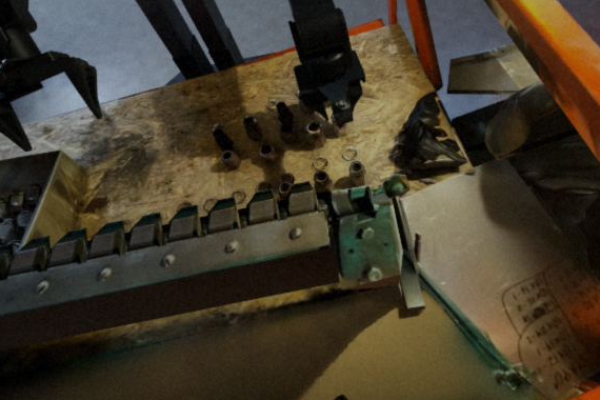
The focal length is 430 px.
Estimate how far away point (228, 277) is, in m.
0.461
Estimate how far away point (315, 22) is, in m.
0.566
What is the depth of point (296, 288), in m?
0.532
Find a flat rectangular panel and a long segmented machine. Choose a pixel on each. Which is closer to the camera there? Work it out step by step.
Flat rectangular panel: at (496, 265), depth ≈ 61.2 cm
Long segmented machine: at (81, 277), depth ≈ 44.9 cm
Comparison: 44.9 < 61.2
Closer to the camera: long segmented machine
